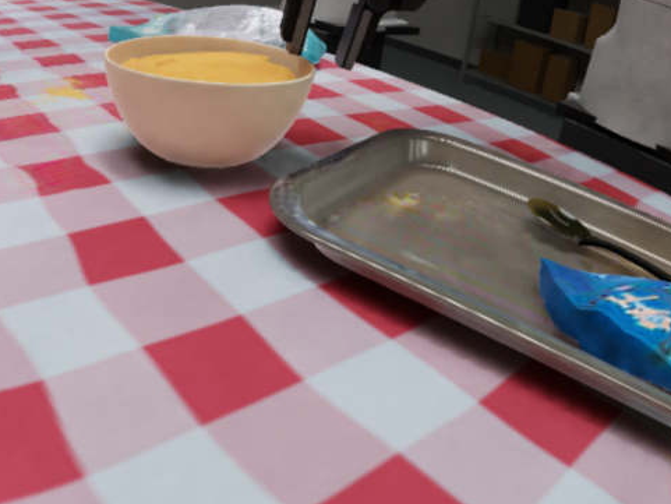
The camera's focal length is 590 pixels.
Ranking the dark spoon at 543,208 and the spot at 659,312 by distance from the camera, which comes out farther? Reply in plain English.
It's the dark spoon at 543,208.
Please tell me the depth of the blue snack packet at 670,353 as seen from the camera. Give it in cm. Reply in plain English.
21.0 centimetres from the camera.
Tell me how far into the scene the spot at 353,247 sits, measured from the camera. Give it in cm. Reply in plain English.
Estimated at 23.6 centimetres.
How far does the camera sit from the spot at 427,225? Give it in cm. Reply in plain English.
Looks like 30.8 centimetres.
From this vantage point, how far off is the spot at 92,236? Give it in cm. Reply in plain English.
I'd say 24.1 centimetres.
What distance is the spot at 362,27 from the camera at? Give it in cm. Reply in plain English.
Maybe 31.9 centimetres.
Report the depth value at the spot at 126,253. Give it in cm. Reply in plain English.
I'd say 23.6 centimetres.
